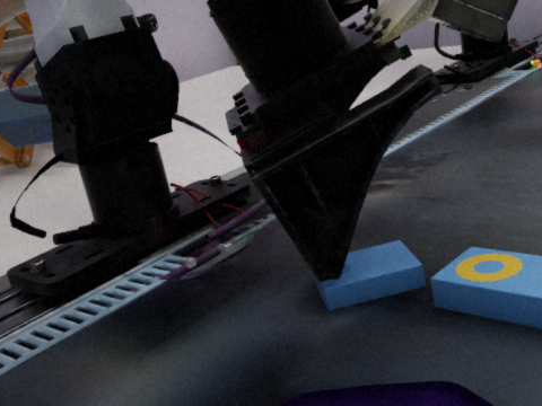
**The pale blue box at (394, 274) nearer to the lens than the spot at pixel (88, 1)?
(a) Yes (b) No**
(a) Yes

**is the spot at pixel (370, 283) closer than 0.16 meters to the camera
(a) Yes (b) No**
(b) No

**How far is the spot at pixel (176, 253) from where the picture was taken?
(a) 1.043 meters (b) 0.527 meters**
(b) 0.527 meters

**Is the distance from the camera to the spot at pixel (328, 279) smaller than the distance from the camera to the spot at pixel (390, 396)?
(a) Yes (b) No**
(b) No

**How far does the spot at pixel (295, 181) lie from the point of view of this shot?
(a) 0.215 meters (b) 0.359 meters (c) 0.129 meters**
(b) 0.359 meters

